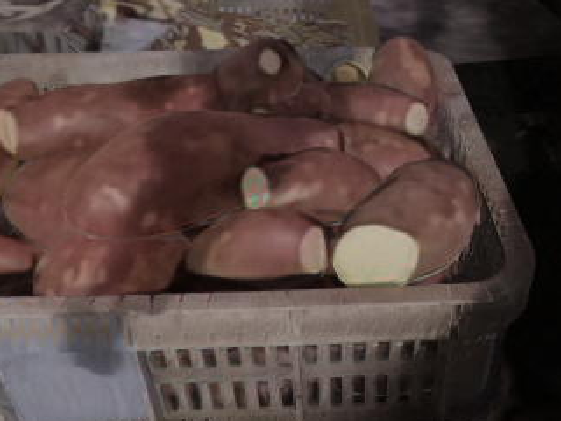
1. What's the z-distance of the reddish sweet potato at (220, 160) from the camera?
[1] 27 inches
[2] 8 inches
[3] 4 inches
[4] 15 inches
4
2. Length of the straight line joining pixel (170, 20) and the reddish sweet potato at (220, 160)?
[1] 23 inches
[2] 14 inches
1
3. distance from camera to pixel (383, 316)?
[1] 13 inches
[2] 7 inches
1
